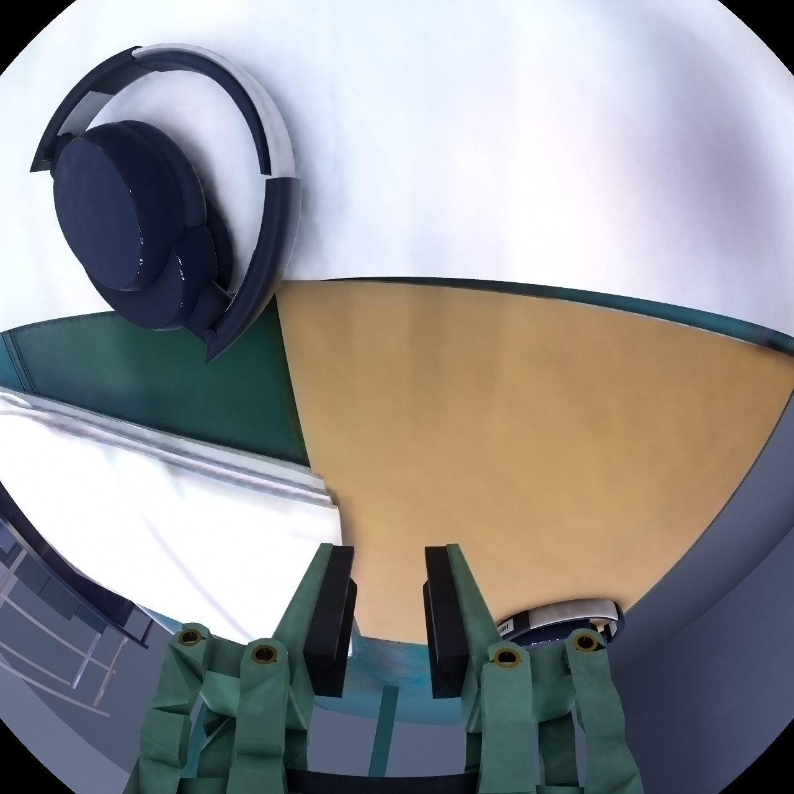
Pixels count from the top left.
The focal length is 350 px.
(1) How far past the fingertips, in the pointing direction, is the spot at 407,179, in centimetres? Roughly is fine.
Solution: 4 cm
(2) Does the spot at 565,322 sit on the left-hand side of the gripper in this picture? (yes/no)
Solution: no
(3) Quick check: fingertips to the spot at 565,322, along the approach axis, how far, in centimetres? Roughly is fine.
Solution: 5 cm
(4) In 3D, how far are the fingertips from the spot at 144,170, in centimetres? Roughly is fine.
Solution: 18 cm
